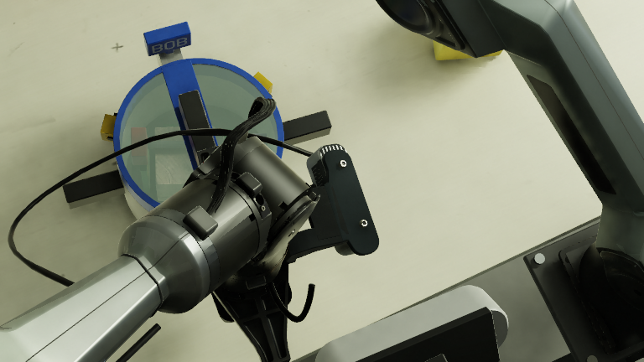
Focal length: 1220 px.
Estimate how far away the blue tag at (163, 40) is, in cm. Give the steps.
Real size ≈ 3.7 cm
Endpoints: (145, 46), (191, 33)
Size in pixels = √((191 - 145)² + (46 - 33)²) = 48 px
Depth = focal length · real size / size in pixels = 1220 · 3.7 / 48 = 94.0 cm
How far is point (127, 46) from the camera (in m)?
1.073
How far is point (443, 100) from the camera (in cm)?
108.6
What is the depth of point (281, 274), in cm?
86.8
